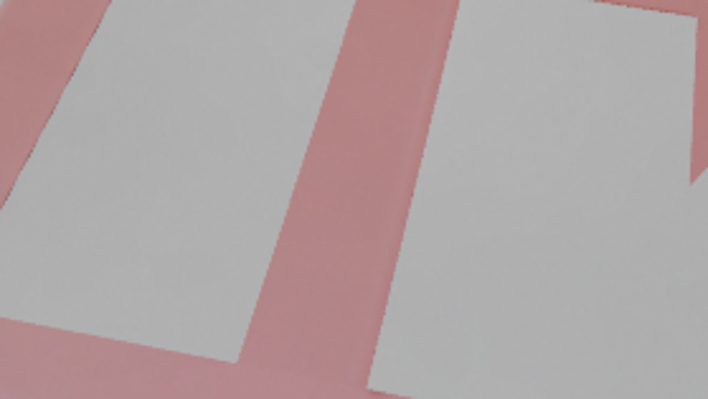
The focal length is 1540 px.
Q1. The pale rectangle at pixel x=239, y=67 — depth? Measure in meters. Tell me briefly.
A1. 0.320 metres, roughly.

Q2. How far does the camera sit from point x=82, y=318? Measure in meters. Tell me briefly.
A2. About 0.262 metres from the camera.

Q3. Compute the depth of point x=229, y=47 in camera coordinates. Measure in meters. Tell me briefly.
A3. Estimated at 0.325 metres.

